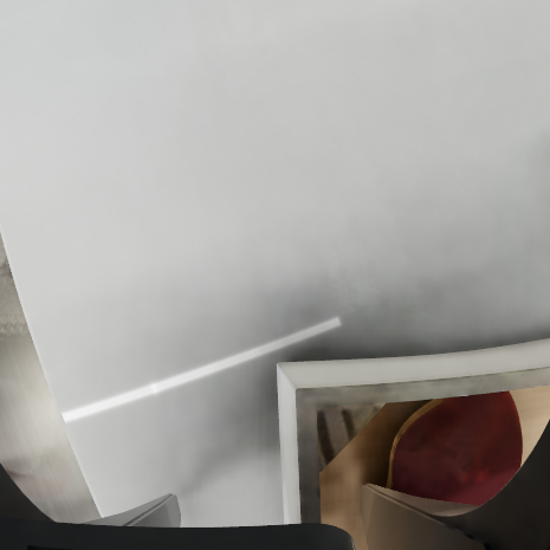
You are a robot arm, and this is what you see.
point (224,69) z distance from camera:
7.1 inches
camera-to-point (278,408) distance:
6.6 inches
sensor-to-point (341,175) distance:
7.0 inches
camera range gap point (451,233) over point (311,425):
2.7 inches
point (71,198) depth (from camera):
6.8 inches
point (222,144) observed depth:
7.0 inches
